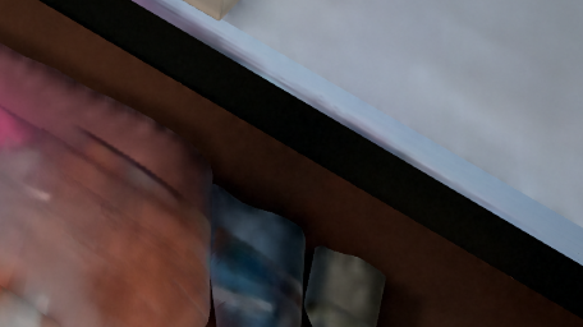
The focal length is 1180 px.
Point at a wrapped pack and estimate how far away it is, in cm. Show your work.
Location: (329, 307)
Edges: (304, 299), (378, 313)
Apparent size = sqrt((378 - 304)^2 + (313 - 299)^2) = 75 px
True size: about 5.5 cm
Depth = focal length * true size / apparent size = 1180 * 5.5 / 75 = 86.5 cm
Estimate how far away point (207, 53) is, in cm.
100.1
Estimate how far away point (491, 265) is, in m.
0.966
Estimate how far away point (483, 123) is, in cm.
39.0
